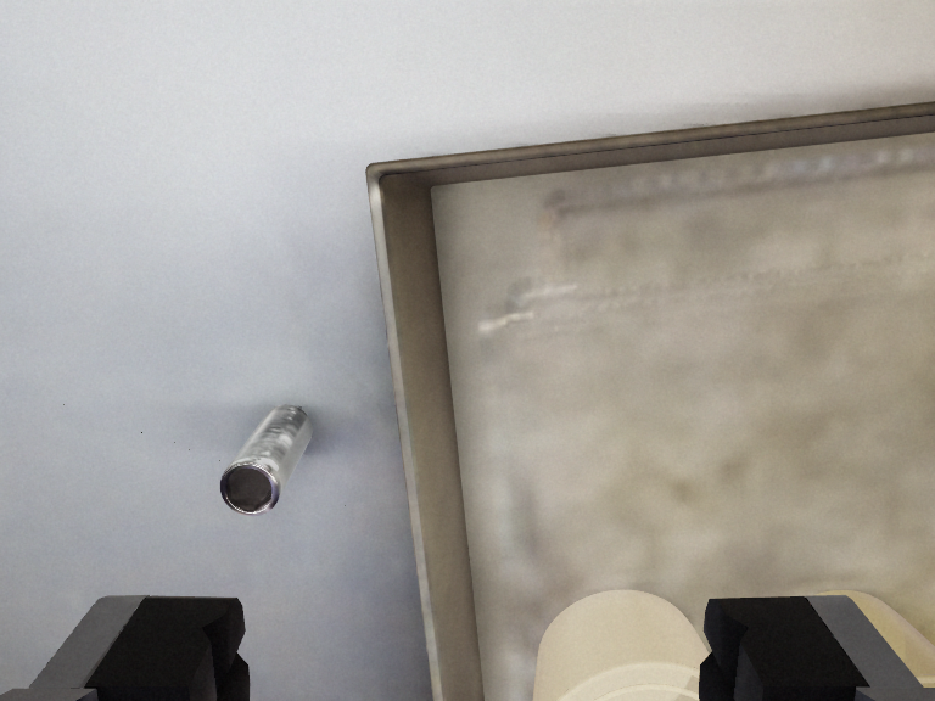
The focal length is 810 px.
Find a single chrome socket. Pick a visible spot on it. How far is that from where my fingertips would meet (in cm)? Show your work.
Where the fingertips would meet: at (474, 641), depth ≈ 9.3 cm
Single chrome socket: at (287, 424), depth ≈ 25.7 cm
Forward = object depth - fingertip depth = 25.7 - 9.3 = 16.4 cm
Right of the fingertips ≈ -5.8 cm
Down from the fingertips ≈ -1.0 cm
Straight-line distance = sqrt(forward^2 + right^2 + down^2) = sqrt(16.4^2 + (-5.8)^2 + (-1.0)^2) = 17.4 cm
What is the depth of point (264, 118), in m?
0.248
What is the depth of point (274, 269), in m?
0.261
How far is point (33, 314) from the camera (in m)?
0.266
